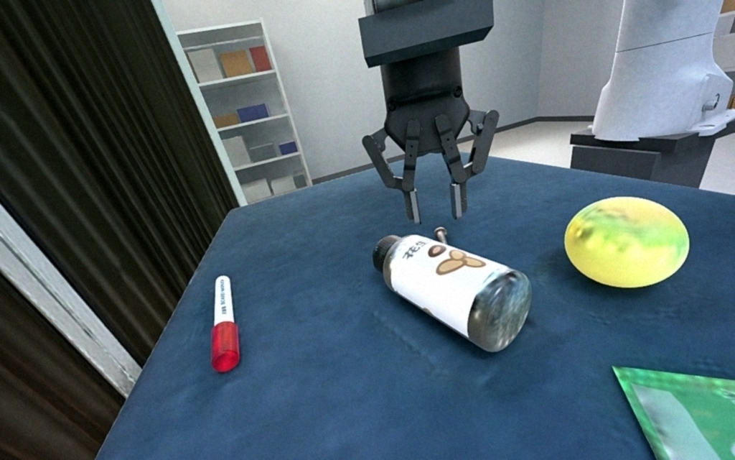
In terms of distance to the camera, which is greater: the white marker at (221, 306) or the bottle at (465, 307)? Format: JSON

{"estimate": "white marker"}

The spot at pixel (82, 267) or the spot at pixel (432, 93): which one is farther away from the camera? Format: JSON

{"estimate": "spot at pixel (82, 267)"}

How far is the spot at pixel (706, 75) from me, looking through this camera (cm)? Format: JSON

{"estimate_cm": 40.1}

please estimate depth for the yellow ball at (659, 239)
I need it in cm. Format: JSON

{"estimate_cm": 17.1}

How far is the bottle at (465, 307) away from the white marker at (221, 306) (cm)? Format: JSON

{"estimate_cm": 22.7}

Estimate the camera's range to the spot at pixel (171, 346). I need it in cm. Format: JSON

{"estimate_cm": 25.3}

